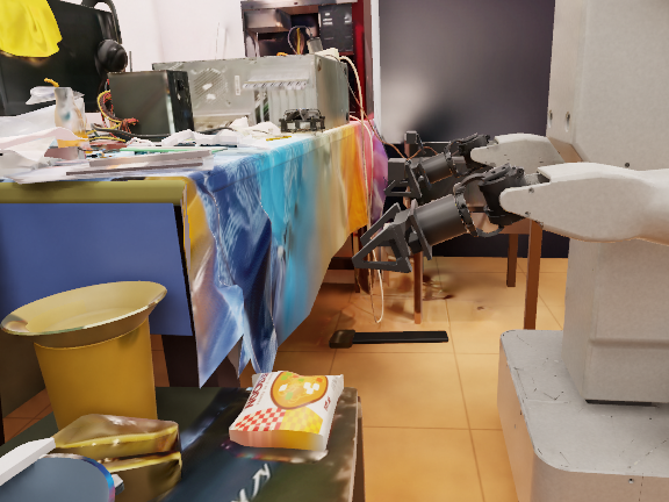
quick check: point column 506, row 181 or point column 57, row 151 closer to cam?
Point column 506, row 181
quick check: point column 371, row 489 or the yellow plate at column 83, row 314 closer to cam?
The yellow plate at column 83, row 314
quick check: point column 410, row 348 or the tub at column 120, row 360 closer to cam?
The tub at column 120, row 360
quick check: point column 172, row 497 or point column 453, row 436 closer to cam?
Point column 172, row 497
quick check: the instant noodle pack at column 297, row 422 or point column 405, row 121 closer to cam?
The instant noodle pack at column 297, row 422
